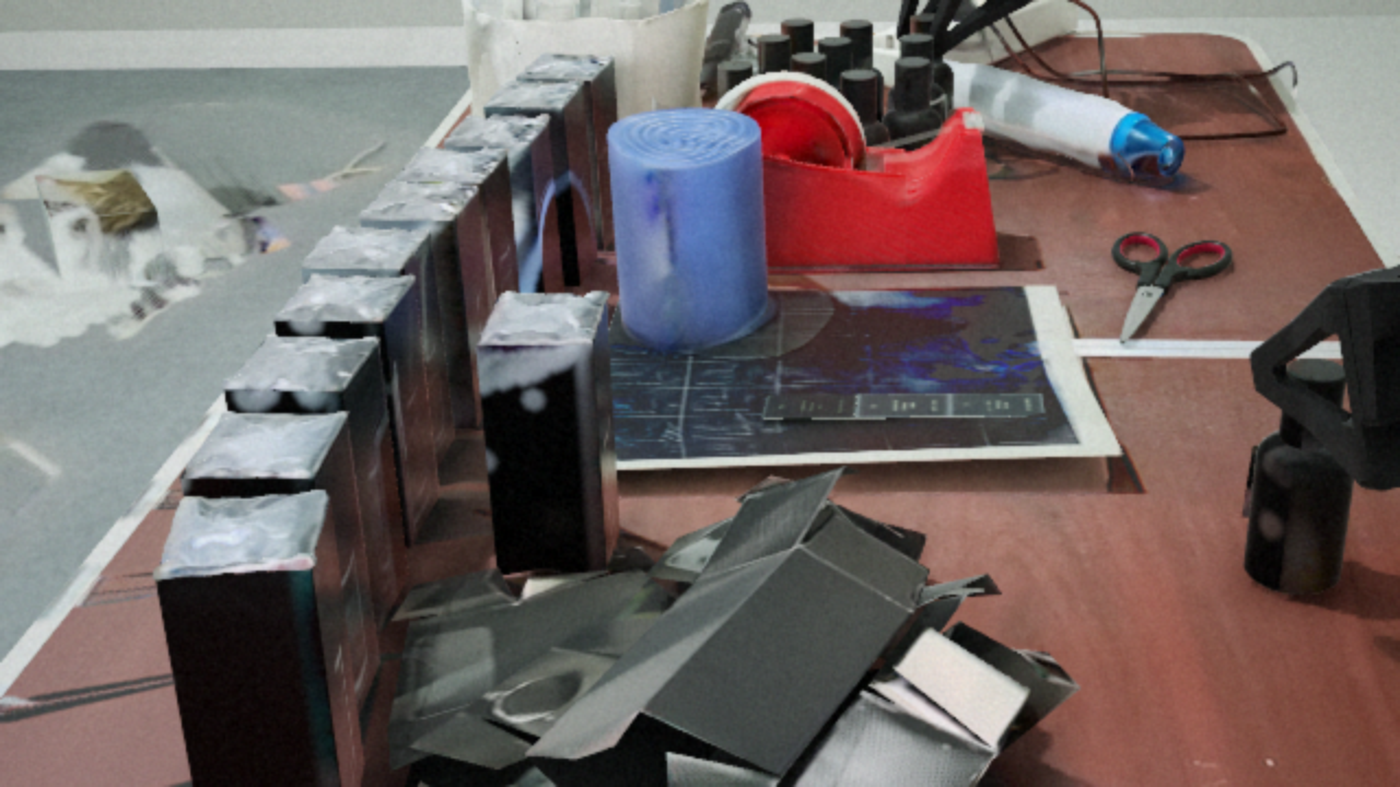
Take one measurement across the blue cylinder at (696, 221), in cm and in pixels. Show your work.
Real span ≈ 7.9 cm
Opposite edges: (614, 225), (765, 219)
Span in the image = √((765 - 614)² + (225 - 219)²) = 151 px
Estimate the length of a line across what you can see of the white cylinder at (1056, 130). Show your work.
Real span ≈ 4.1 cm
Opposite edges: (1050, 152), (1069, 90)
Span in the image = √((1069 - 1050)² + (152 - 90)²) = 65 px
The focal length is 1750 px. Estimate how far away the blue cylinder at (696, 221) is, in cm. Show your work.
Distance = focal length × real span / span in the image = 1750 × 7.9 / 151 = 91.6 cm
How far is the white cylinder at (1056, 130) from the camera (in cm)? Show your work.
Distance = focal length × real span / span in the image = 1750 × 4.1 / 65 = 110.4 cm
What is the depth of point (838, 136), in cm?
94.7
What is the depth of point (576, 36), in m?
1.031
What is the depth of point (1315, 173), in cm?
107.4
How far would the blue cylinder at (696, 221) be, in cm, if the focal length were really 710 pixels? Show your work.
Distance = focal length × real span / span in the image = 710 × 7.9 / 151 = 37.1 cm
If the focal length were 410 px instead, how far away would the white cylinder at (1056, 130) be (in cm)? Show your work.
Distance = focal length × real span / span in the image = 410 × 4.1 / 65 = 25.9 cm
